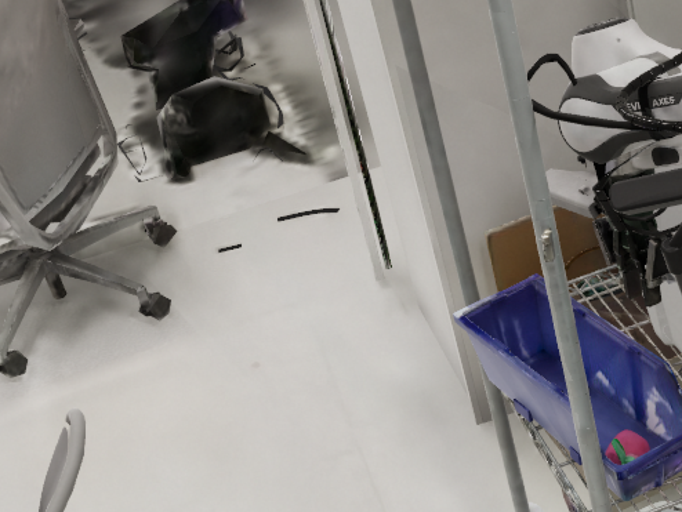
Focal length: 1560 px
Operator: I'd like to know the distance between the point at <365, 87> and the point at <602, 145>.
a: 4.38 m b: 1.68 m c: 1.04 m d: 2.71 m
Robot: b
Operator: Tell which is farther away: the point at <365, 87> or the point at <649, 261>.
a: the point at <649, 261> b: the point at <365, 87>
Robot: b
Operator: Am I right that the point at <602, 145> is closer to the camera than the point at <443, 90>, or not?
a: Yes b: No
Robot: a
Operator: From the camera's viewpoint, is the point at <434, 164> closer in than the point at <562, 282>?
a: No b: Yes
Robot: a
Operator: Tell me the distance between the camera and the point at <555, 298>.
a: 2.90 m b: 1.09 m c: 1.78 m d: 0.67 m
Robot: c
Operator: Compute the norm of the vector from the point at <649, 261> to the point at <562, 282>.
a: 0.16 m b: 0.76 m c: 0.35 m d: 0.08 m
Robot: a
